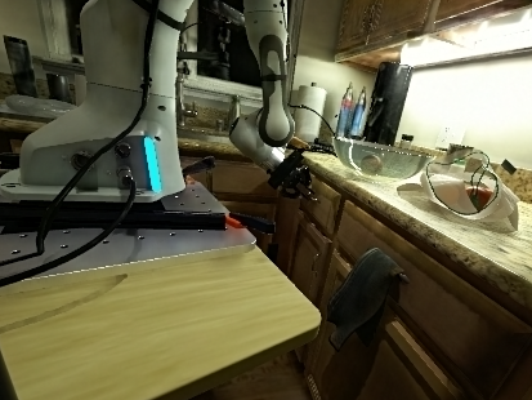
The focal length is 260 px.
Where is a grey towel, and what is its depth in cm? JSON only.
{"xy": [369, 285], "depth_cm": 53.9}
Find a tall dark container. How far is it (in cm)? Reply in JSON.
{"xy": [18, 53], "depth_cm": 99.5}
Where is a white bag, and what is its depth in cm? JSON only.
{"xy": [469, 164], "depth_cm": 59.0}
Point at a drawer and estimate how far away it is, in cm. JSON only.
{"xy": [483, 325], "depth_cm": 37.5}
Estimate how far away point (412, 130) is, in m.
1.344
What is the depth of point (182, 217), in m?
0.371
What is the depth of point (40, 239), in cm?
25.1
